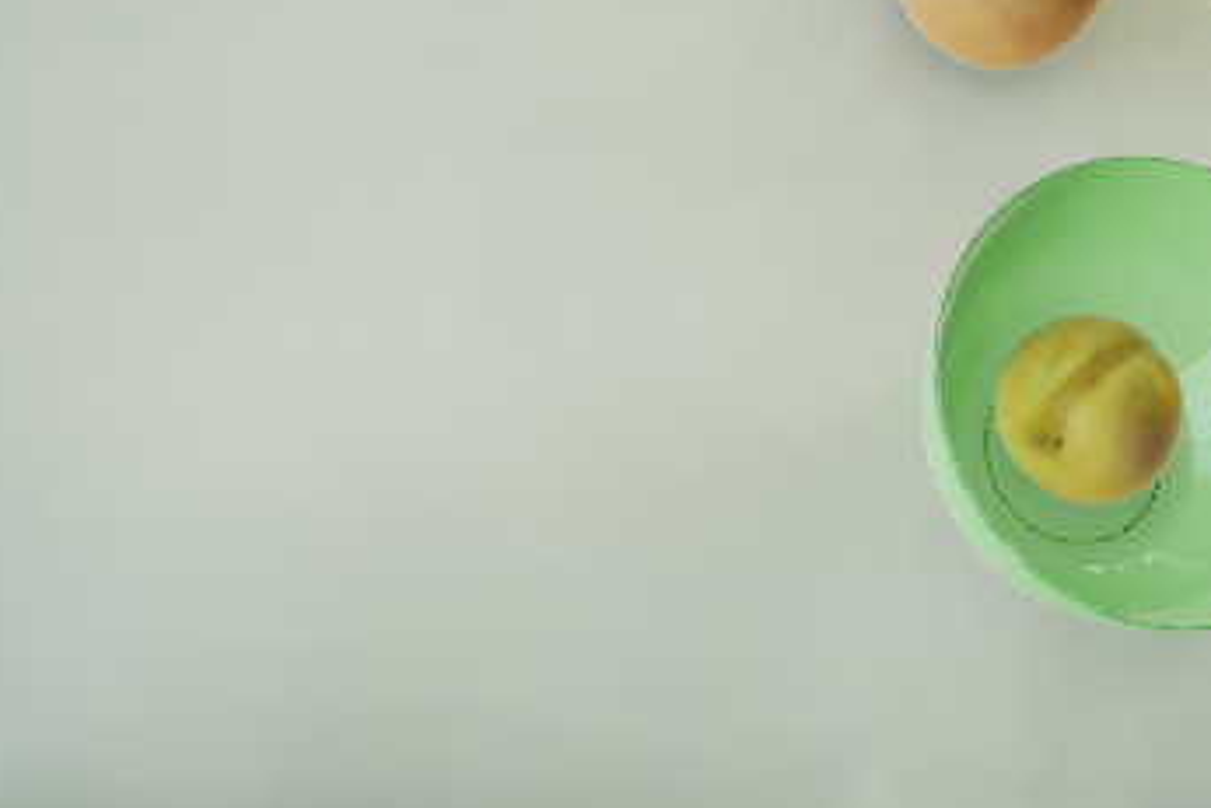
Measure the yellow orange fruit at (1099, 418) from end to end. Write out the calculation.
Physical size ≈ 6.2 cm
Edge pixels: (1022, 341), (1158, 477)
Size in pixels = √((1158 - 1022)² + (477 - 341)²) = 192 px
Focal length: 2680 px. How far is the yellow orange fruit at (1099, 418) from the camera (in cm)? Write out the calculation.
Distance from the camera = focal length × physical size / size in pixels = 2680 × 6.2 / 192 = 86.5 cm
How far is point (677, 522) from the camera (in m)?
0.86
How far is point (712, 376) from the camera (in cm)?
87.5
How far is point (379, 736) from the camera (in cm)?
80.7
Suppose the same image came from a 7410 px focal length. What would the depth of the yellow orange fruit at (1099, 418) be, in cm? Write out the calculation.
Distance from the camera = focal length × physical size / size in pixels = 7410 × 6.2 / 192 = 239.3 cm
